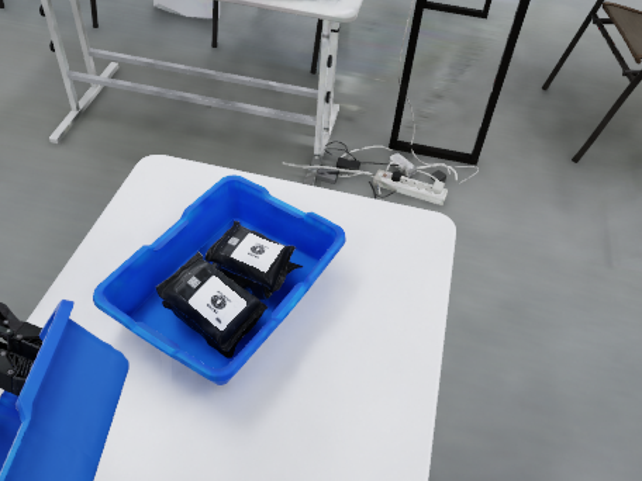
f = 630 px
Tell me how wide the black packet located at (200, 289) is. 0.08 meters.
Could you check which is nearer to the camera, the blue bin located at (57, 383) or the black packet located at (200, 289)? The blue bin.
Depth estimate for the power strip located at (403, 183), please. 2.24 meters.
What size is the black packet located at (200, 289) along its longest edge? 0.13 meters.
